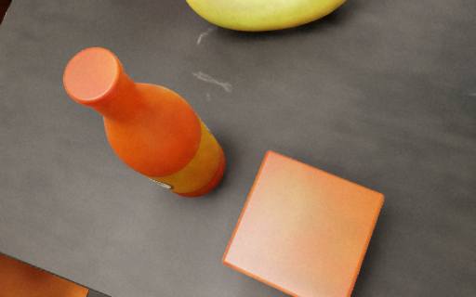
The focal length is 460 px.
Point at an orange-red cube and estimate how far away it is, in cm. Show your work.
Location: (280, 216)
Edges: (243, 208), (364, 255)
Apparent size = sqrt((364 - 243)**2 + (255 - 208)**2) = 130 px
Real size ~ 4.6 cm
Distance from the camera = focal length * real size / apparent size = 460 * 4.6 / 130 = 16.3 cm
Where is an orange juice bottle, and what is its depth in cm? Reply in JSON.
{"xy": [91, 77], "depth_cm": 12.5}
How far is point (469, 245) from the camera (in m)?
0.199
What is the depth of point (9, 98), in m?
0.259
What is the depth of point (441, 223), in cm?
20.4
